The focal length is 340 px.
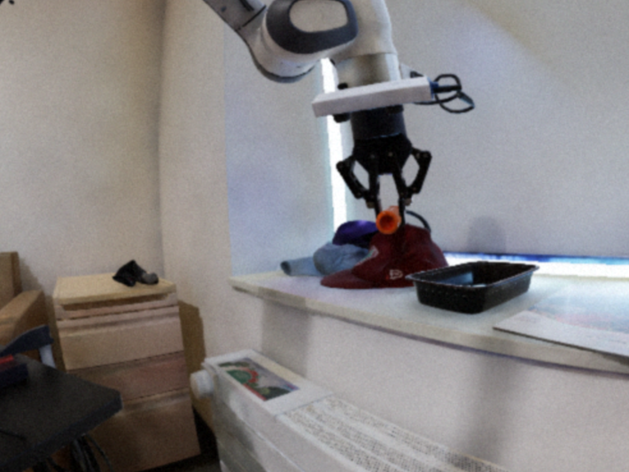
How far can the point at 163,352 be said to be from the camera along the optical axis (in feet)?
3.062

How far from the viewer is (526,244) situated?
24.59 inches

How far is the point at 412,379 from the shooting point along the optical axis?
422mm

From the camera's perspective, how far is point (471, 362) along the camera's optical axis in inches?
13.89

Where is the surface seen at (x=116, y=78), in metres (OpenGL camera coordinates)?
(-0.933, 0.764, -1.294)

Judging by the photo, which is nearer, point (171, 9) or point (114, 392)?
point (114, 392)

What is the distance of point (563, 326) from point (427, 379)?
187 mm

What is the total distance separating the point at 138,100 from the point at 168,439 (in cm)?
147.6

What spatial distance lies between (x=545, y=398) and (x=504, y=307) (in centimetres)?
15.9

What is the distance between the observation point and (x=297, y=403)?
0.509 m

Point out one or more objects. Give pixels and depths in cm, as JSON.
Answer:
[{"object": "thin rectangular slab", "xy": [581, 316], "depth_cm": 31.3}, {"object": "furniture", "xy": [82, 344], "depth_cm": 76.5}, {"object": "black container", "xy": [437, 291], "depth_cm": 43.6}, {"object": "black sock", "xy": [124, 271], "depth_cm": 99.2}]

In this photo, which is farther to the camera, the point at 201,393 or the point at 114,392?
the point at 201,393

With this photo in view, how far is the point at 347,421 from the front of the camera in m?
0.453

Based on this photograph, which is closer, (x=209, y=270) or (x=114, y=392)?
(x=114, y=392)

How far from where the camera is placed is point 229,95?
0.836m

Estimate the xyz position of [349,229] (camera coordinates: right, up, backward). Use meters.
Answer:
(0.089, 0.016, -0.843)

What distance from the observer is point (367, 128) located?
40.9 cm

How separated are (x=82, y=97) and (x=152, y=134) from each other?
403mm
